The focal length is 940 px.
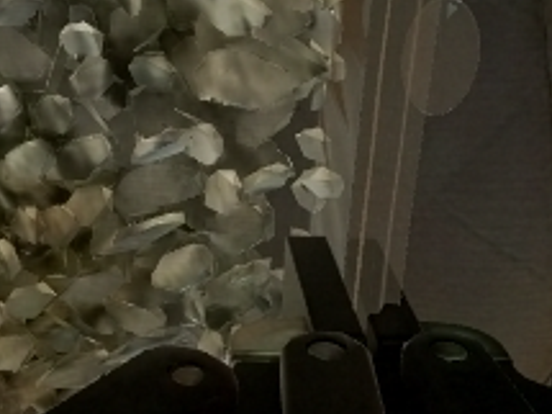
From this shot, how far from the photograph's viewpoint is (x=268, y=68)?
0.17m

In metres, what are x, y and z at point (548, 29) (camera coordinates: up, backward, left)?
(0.042, -0.225, -0.064)

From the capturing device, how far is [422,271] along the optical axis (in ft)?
0.84

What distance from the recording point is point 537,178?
242 millimetres

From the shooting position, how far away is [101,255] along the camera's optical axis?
0.20 metres

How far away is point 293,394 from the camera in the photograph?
11.5 centimetres

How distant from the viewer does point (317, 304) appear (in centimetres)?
14.2

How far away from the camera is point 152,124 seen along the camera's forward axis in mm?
192

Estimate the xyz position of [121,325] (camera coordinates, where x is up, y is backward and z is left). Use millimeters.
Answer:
(-26, -207, 34)

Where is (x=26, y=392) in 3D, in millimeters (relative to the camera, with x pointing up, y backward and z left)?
(-42, -214, 57)

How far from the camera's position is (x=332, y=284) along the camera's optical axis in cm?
14.9

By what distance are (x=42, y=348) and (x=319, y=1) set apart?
0.346 feet

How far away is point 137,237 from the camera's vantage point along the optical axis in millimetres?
184

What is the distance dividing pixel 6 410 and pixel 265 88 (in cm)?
10.1

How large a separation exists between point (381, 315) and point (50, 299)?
84 mm
